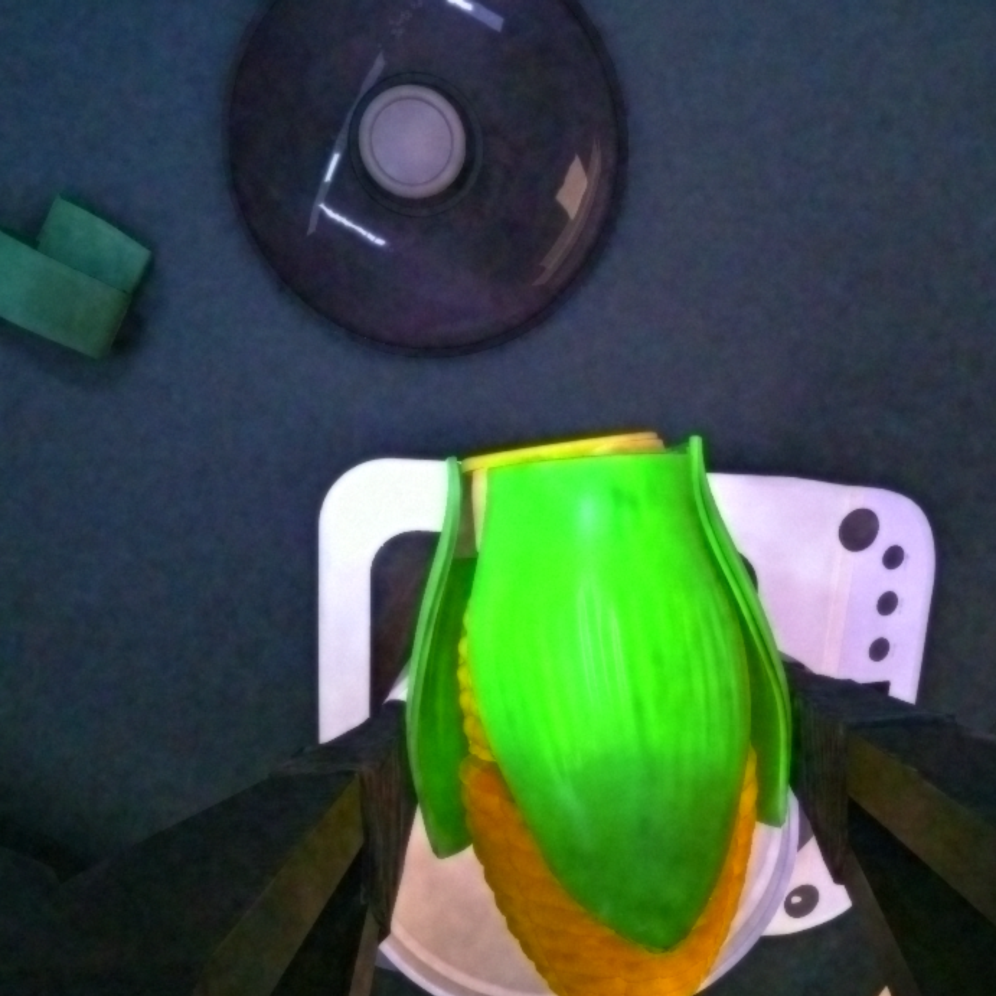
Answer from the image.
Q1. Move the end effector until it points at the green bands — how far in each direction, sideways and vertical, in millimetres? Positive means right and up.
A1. (-134, 25)

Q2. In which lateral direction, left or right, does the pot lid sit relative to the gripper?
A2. left

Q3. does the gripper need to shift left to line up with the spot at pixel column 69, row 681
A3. yes

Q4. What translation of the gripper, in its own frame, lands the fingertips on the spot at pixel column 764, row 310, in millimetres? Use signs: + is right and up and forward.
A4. (64, 11, 184)

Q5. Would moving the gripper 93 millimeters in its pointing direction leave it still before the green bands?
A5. yes

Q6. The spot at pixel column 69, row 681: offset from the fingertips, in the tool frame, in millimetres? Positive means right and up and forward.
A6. (-159, -105, 164)

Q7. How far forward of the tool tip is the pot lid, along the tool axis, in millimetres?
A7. 175

